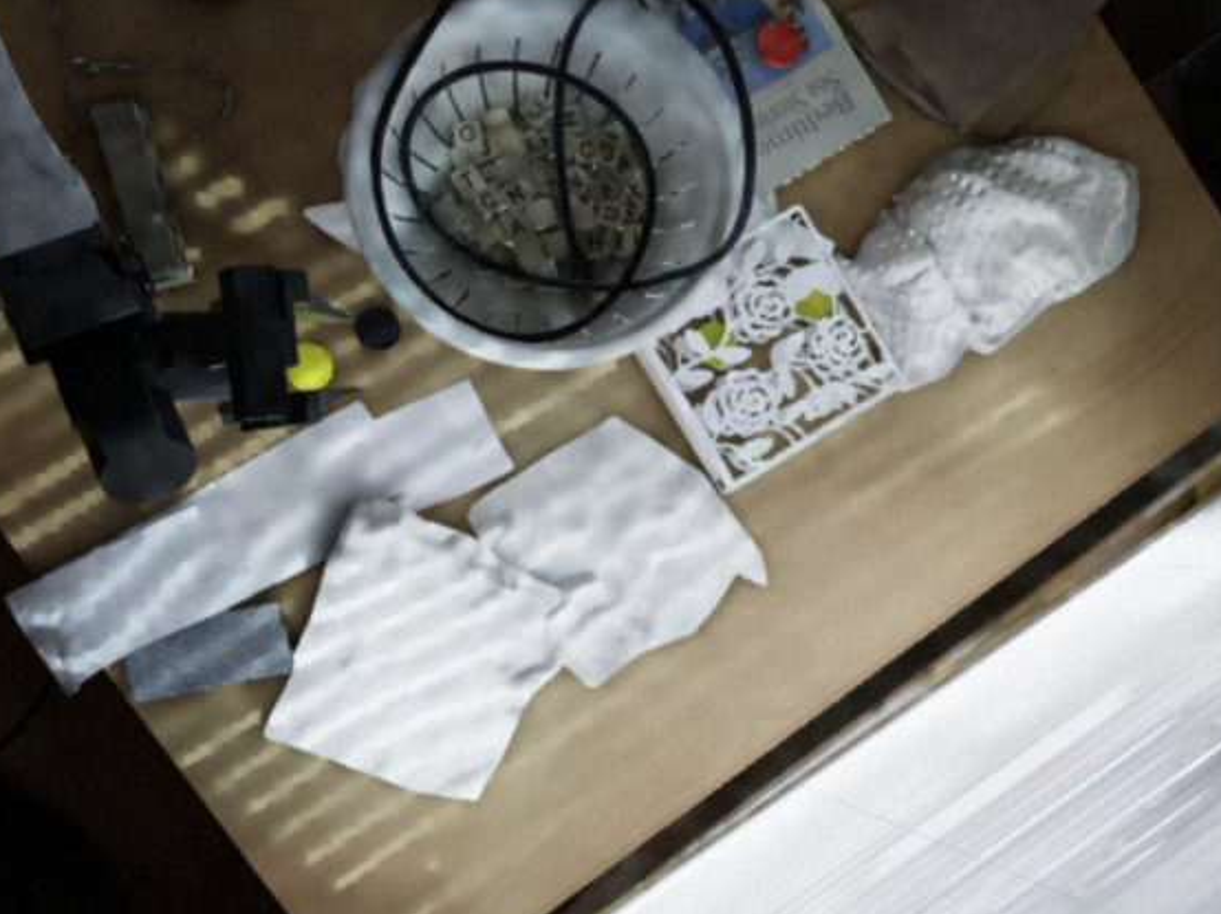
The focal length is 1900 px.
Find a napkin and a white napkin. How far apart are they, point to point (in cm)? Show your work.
Napkin: pixel (627, 514), depth ≈ 141.2 cm
White napkin: pixel (441, 644), depth ≈ 136.2 cm
Difference across the image ≈ 15.8 cm
Depth difference = 141.2 - 136.2 = 5.0 cm
Total distance = √(difference across the image² + depth difference²) = √(15.8² + 5.0²) = 16.6 cm
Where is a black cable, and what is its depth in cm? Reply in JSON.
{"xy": [574, 260], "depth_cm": 136.5}
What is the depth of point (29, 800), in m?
1.965
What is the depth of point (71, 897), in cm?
195.6
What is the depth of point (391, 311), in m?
1.365
